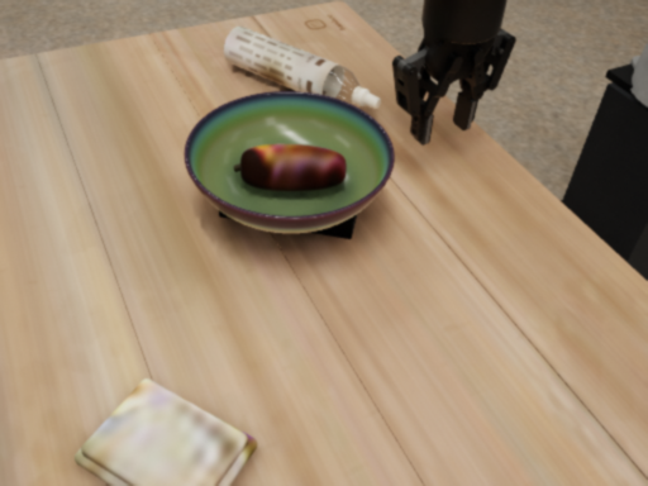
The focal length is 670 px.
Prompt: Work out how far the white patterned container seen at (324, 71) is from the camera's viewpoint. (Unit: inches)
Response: 31.5 in

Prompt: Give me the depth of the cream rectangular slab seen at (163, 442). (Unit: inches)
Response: 18.8 in

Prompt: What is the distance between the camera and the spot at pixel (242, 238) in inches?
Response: 25.9 in

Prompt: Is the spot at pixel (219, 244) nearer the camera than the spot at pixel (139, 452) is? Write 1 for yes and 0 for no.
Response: 0

